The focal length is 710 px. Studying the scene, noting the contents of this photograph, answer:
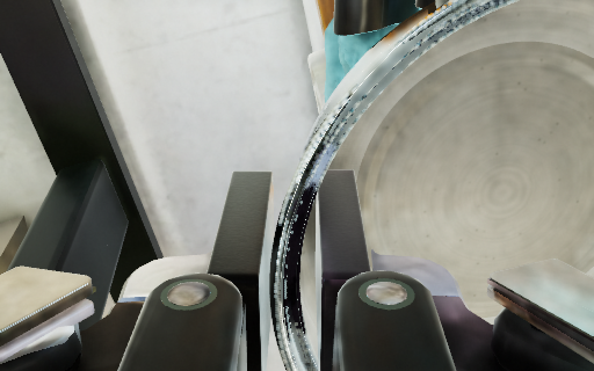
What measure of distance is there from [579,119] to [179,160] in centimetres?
67.8

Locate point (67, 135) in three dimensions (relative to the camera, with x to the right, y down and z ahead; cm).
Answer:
(-23.1, -5.1, 72.2)

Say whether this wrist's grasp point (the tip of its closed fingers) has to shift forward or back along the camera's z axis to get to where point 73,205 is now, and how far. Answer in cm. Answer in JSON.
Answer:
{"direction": "forward", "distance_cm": 50.8}

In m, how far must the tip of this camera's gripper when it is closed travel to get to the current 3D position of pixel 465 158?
0.04

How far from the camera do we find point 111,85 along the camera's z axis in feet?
2.45

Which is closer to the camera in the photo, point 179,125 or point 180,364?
point 180,364

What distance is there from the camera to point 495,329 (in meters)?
0.08

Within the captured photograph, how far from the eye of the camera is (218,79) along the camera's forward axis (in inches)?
29.62

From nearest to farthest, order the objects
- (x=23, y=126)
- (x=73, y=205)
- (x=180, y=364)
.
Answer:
(x=180, y=364), (x=73, y=205), (x=23, y=126)

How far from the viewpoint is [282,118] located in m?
0.78

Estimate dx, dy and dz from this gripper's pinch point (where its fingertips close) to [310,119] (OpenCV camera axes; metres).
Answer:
(0.015, -0.077, 0.648)

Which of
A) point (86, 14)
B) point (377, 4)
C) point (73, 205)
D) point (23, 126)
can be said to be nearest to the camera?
point (377, 4)

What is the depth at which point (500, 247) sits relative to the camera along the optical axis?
0.15 meters

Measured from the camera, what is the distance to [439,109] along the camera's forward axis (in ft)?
0.43

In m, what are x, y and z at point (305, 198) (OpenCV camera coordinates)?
(0.001, 0.002, 0.106)

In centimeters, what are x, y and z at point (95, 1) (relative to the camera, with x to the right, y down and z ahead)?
(-20.0, -18.2, 70.9)

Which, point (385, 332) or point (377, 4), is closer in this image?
point (385, 332)

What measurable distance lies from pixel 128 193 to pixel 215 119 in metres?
0.12

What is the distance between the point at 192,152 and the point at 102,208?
0.13 m

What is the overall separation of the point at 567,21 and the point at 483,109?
0.070 ft

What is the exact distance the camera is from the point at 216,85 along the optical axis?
2.477 feet

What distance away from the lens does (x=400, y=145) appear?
134 mm

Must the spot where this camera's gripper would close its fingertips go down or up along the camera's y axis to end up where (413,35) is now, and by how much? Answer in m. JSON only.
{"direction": "up", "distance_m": 0.026}

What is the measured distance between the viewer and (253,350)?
9.8 cm

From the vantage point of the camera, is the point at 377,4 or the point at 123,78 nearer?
the point at 377,4

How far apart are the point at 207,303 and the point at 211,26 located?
671mm

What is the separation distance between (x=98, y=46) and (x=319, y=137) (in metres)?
0.68
